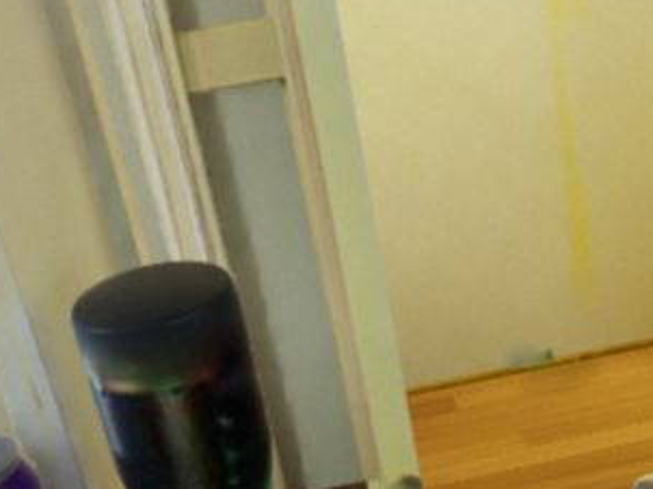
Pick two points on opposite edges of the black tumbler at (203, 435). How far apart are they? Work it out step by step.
Physical size ≈ 8.2 cm
Edges: (114, 464), (267, 415)
Size in pixels = √((267 - 114)² + (464 - 415)²) = 161 px
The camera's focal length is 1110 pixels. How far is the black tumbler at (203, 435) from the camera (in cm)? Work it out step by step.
Distance from the camera = focal length × physical size / size in pixels = 1110 × 8.2 / 161 = 56.5 cm
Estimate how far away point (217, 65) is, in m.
1.586
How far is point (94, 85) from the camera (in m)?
0.824
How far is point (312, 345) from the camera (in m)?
1.821
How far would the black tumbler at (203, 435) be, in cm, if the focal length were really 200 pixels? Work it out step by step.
Distance from the camera = focal length × physical size / size in pixels = 200 × 8.2 / 161 = 10.2 cm
